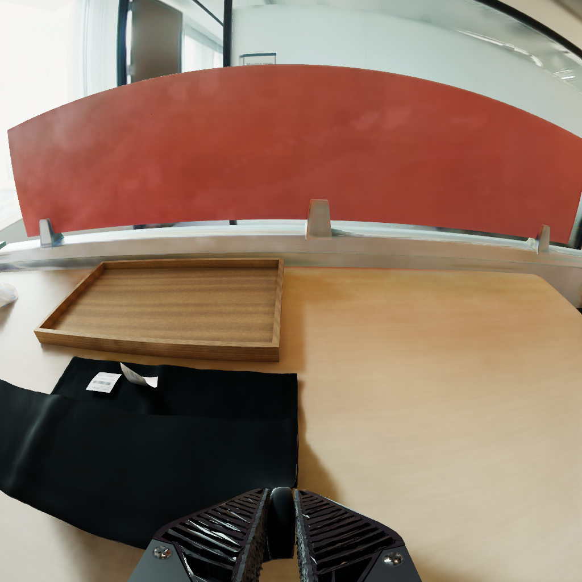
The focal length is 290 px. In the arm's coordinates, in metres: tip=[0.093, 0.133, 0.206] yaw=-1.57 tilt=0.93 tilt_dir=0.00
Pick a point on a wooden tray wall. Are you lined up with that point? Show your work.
Wooden tray wall: at (268, 352)
Where the gripper would land, going straight down: (285, 544)
Gap right in the image ~ -0.022 m
Gap up in the image ~ 0.211 m
Image right, in the arm's axes = (cos(yaw), sin(yaw)) = (cos(-1.57), sin(-1.57)) = (0.001, -1.000)
Image up, in the arm's axes = (-sin(yaw), cos(yaw)) = (1.000, 0.001)
Move = gap right * image right + gap up * image up = -0.022 * (0.001, -1.000) + 0.211 * (1.000, 0.001) = (0.211, 0.022) m
Target = tip + move = (0.093, 0.133) + (0.211, 0.022) = (0.304, 0.155) m
Length of the move = sqrt(0.211**2 + 0.022**2) = 0.212 m
Lined up (within 0.02 m)? 0.212 >= 0.02, so no
